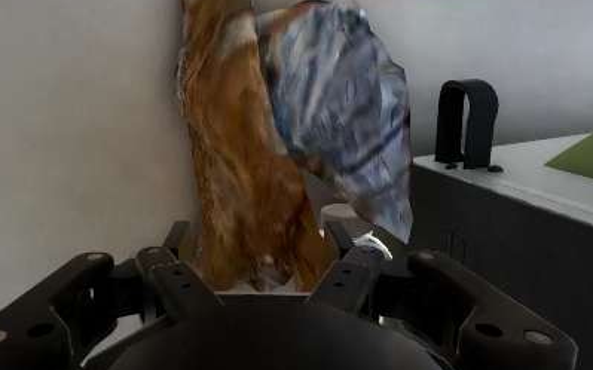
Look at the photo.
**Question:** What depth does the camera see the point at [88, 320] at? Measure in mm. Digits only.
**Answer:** 142

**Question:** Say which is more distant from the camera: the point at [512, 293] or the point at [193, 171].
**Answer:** point at [193, 171]

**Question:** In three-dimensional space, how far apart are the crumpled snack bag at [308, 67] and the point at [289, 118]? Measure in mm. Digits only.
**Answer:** 24

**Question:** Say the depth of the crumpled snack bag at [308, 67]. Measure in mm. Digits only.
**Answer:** 194

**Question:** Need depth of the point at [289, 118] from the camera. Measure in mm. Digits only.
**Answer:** 197

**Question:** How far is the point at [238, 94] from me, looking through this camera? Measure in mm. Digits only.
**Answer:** 187

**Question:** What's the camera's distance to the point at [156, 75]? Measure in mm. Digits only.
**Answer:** 212

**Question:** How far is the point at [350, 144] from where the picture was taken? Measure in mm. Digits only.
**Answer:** 200

